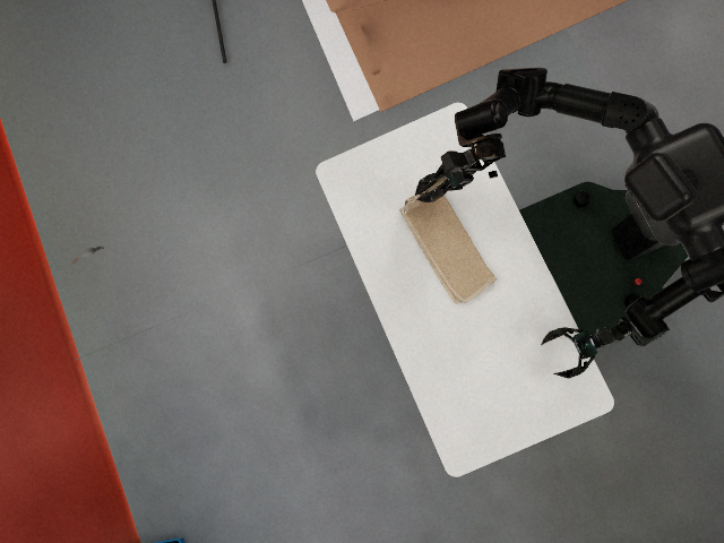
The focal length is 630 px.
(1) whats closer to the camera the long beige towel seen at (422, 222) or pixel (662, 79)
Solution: The long beige towel seen at (422, 222)
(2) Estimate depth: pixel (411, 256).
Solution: 2.2 m
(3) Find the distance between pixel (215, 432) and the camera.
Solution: 3.0 m
